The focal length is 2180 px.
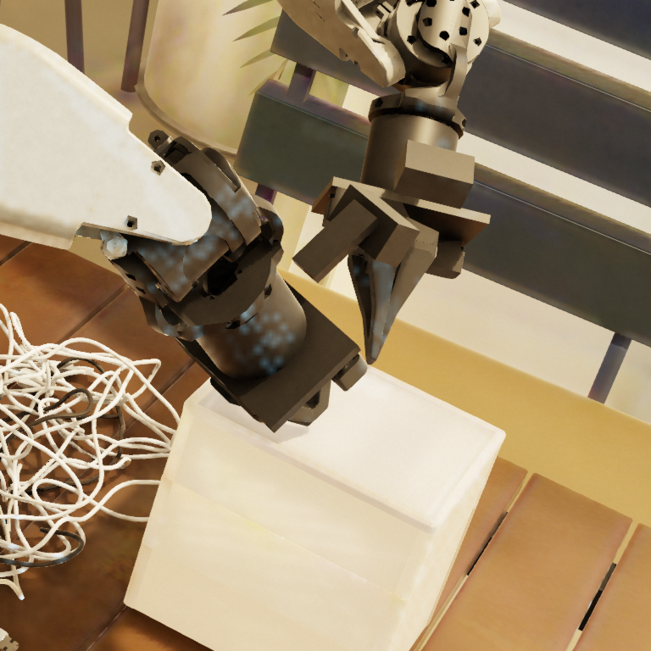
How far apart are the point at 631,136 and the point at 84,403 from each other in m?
0.929

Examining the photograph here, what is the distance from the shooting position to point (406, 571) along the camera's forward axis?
125.5cm

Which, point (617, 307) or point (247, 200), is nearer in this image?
point (247, 200)

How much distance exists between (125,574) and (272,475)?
6.21 inches

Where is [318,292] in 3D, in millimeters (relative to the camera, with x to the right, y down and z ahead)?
(-8, -36, 2427)

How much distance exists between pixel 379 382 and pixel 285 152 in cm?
106.6

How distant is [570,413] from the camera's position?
2362 millimetres

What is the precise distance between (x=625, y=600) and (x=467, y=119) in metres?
0.909

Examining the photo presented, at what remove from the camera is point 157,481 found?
140.0 centimetres

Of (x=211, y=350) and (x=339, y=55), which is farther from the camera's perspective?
(x=339, y=55)

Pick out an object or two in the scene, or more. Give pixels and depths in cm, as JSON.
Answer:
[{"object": "white charging cable", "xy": [93, 420], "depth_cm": 141.2}]

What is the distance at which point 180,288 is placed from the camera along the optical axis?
108.2cm

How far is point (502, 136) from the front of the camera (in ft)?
7.580

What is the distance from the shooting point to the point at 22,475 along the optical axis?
142.6 centimetres

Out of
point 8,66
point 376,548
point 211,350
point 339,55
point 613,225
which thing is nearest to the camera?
point 8,66

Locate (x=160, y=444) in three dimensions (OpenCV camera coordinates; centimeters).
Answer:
(-10.9, 7.9, 144.6)

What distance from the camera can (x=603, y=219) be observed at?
7.715ft

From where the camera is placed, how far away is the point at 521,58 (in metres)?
2.269
